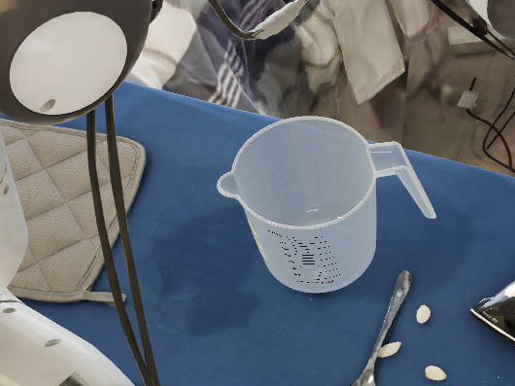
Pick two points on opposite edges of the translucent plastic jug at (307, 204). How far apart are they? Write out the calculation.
Actual span ≈ 15.6 cm
Endpoints: (254, 239), (401, 145)
Apparent span = √((401 - 254)² + (239 - 145)²) = 174 px
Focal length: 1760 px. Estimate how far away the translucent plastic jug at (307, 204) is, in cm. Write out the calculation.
Depth = focal length · actual span / apparent span = 1760 · 15.6 / 174 = 157.8 cm
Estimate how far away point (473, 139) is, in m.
3.059
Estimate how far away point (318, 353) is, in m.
1.573
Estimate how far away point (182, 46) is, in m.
2.243
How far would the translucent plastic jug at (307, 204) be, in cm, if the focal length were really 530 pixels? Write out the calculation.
Depth = focal length · actual span / apparent span = 530 · 15.6 / 174 = 47.5 cm
